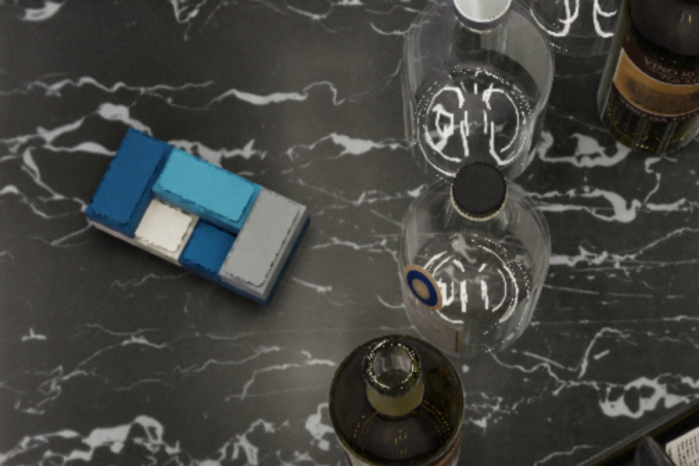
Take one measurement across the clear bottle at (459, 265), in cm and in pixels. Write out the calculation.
Physical size ~ 8.8 cm
Edges: (398, 265), (548, 265)
Size in the image = 548 - 398 = 150 px
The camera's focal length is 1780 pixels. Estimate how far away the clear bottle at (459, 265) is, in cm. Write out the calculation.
Distance = focal length * physical size / size in the image = 1780 * 8.8 / 150 = 104.4 cm
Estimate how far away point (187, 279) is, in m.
1.174
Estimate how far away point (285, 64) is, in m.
1.208
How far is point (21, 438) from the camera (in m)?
1.149
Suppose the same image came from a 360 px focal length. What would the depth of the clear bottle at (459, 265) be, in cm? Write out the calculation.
Distance = focal length * physical size / size in the image = 360 * 8.8 / 150 = 21.1 cm
